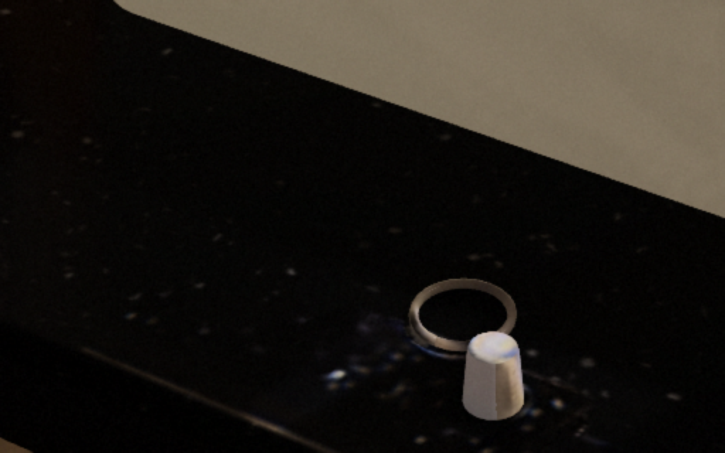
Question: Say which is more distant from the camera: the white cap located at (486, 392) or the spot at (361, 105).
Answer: The spot at (361, 105).

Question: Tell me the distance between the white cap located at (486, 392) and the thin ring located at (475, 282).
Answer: 5.1 centimetres.

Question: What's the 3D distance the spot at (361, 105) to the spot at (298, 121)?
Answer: 1.9 centimetres.

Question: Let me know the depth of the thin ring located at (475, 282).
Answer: 72.5 centimetres.

